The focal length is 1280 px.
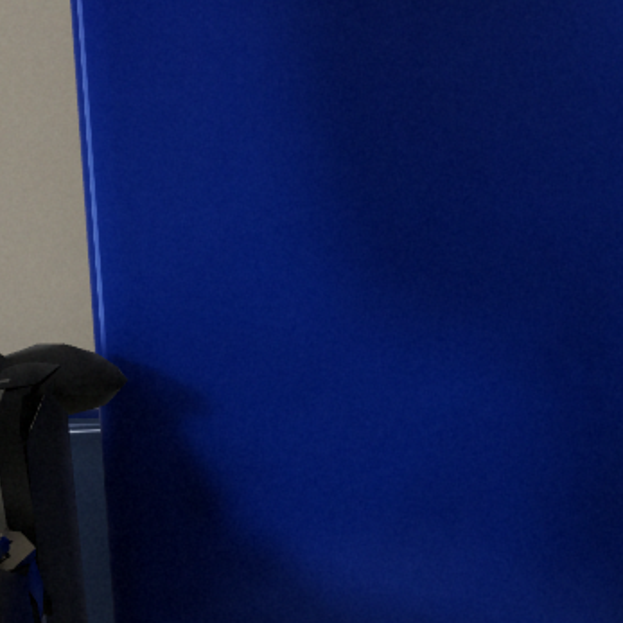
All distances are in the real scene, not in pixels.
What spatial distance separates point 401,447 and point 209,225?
3.4 cm

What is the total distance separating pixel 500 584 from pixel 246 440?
3.5 cm

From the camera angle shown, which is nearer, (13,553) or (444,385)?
(13,553)

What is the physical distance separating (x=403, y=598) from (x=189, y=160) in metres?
0.057

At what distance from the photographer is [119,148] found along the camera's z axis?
142 millimetres

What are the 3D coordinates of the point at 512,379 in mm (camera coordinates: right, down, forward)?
(23, 8, 146)

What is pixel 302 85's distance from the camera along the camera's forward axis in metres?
0.140

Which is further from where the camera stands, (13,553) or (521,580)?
(521,580)

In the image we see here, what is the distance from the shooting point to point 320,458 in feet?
0.488

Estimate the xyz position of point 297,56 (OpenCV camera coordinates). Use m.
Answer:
(-0.001, -0.027, 0.139)

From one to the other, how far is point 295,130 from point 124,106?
19mm

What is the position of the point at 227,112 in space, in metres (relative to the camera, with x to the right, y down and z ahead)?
(-0.009, -0.021, 0.141)

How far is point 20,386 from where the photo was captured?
126mm

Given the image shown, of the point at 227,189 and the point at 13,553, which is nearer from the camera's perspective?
the point at 13,553

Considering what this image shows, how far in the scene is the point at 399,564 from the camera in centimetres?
15.1

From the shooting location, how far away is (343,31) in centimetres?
13.8

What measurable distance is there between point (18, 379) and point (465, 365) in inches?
1.96

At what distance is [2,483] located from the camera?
0.114 meters

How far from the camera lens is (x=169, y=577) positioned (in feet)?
0.501

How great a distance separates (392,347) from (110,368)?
0.107ft

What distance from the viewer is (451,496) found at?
5.87 inches
